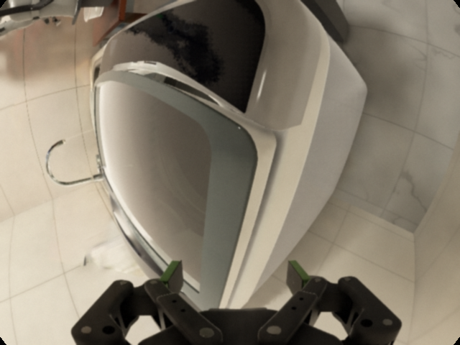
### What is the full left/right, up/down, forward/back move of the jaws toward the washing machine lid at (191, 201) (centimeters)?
5.0 cm to the left, 5.2 cm up and 7.1 cm forward

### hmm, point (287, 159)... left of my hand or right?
Right

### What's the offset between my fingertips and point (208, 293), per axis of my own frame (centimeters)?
3.7 cm to the left, 9.2 cm down and 10.1 cm forward

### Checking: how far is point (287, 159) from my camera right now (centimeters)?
Around 17.7 cm

